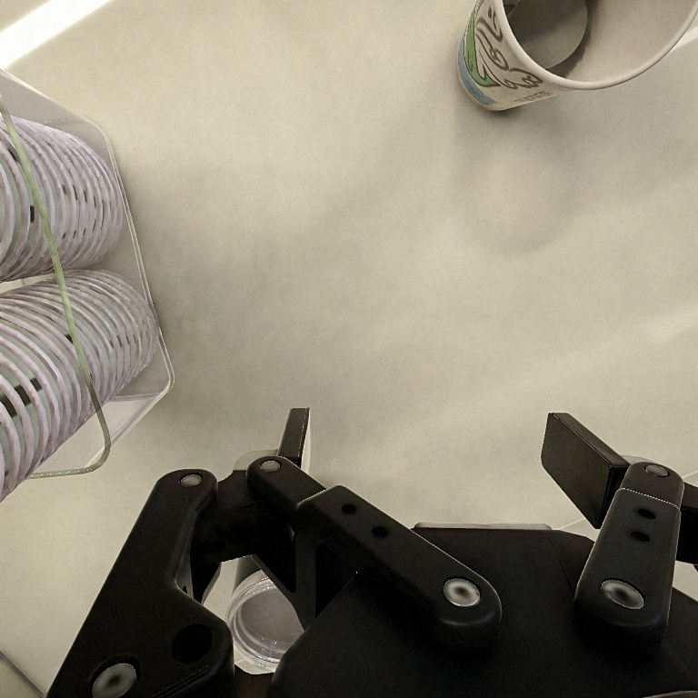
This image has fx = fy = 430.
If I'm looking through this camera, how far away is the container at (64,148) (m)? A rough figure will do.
~0.23 metres.
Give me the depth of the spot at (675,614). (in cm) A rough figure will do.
~7 centimetres.
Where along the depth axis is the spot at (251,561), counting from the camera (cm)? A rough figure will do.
~27 centimetres.
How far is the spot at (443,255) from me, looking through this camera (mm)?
~318 millimetres.
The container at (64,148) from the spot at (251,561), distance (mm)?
~263 millimetres.
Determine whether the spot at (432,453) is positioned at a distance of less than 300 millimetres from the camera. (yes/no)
No.
